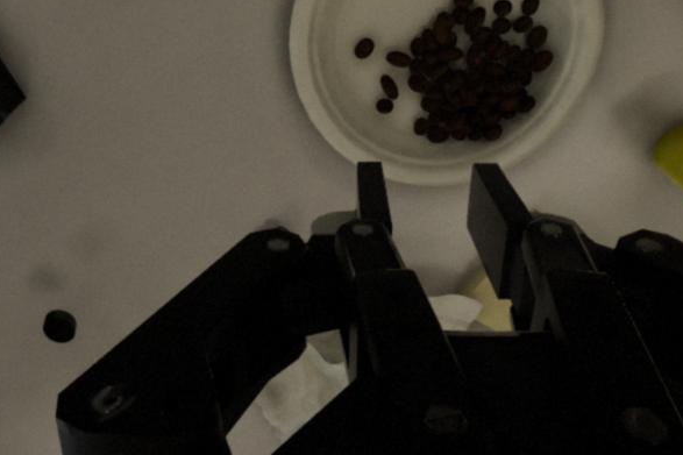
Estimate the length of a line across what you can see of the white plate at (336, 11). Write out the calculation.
Physical size ~ 15.1 cm
Opposite edges: (289, 41), (602, 41)
Apparent size = 602 - 289 = 313 px
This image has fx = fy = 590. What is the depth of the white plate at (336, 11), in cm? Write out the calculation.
Depth = focal length * physical size / apparent size = 590 * 15.1 / 313 = 28.5 cm
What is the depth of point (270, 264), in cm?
11.6
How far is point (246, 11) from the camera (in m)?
0.29
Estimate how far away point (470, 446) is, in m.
0.07
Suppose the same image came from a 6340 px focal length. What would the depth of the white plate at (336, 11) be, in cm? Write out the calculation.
Depth = focal length * physical size / apparent size = 6340 * 15.1 / 313 = 305.9 cm
